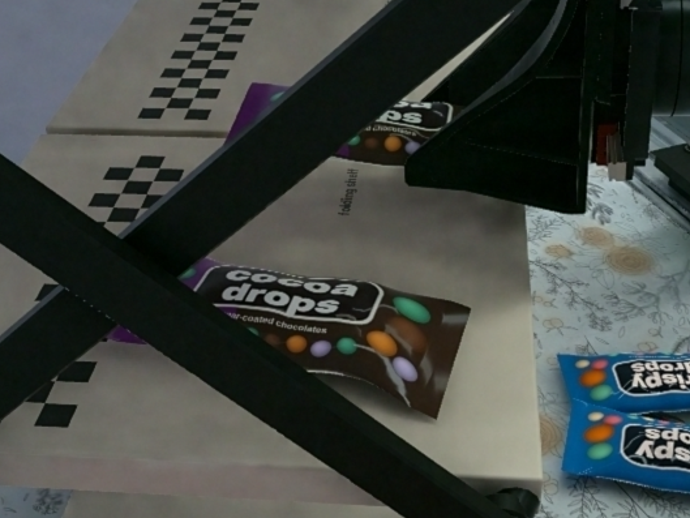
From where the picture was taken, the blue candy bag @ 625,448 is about 68.3 centimeters away.
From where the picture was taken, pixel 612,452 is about 68.4 centimeters away.
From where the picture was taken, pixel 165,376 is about 42.7 centimeters away.
